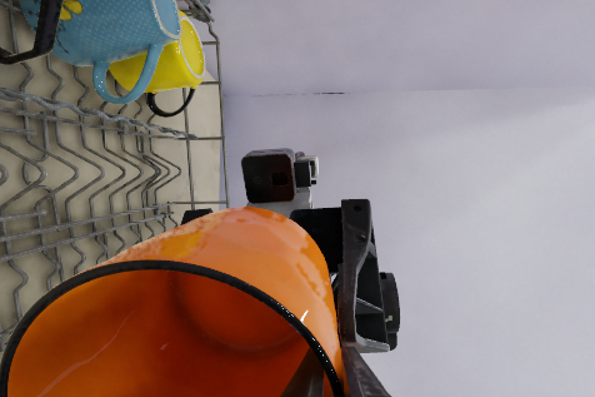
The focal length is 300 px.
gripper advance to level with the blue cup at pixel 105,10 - 25 centimeters
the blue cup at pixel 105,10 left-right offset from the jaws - Left by 19 centimeters
